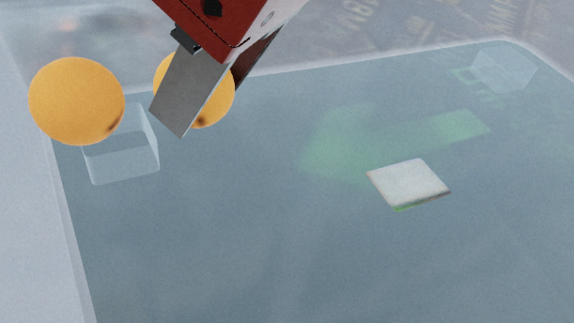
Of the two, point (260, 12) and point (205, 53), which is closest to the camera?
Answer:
point (260, 12)
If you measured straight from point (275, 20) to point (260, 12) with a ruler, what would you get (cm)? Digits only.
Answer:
2.1
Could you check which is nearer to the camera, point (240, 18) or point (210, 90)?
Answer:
point (240, 18)
